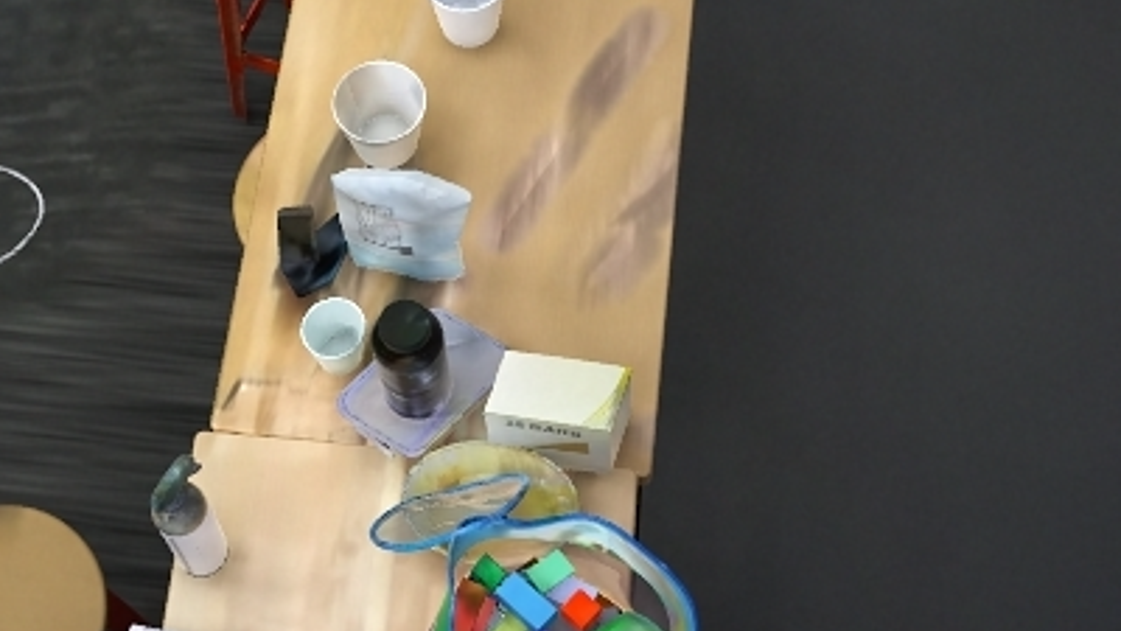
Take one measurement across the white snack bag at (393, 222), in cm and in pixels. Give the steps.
True span ≈ 17.4 cm
Edges: (339, 218), (462, 229)
Apparent span = sqrt((462 - 339)^2 + (229 - 218)^2) = 123 px
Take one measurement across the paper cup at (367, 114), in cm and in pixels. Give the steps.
True span ≈ 13.2 cm
Edges: (333, 114), (422, 114)
Apparent span = 422 - 333 = 89 px
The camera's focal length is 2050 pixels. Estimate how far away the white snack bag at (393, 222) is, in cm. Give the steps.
Depth = focal length * true span / apparent span = 2050 * 17.4 / 123 = 290.0 cm
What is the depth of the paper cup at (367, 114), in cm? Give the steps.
Depth = focal length * true span / apparent span = 2050 * 13.2 / 89 = 304.0 cm
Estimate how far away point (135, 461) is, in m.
3.837
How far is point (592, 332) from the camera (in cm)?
278.6
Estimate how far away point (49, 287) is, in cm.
402.3
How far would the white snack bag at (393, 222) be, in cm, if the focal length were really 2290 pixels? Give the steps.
Depth = focal length * true span / apparent span = 2290 * 17.4 / 123 = 324.0 cm
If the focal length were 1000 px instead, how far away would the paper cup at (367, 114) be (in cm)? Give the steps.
Depth = focal length * true span / apparent span = 1000 * 13.2 / 89 = 148.3 cm
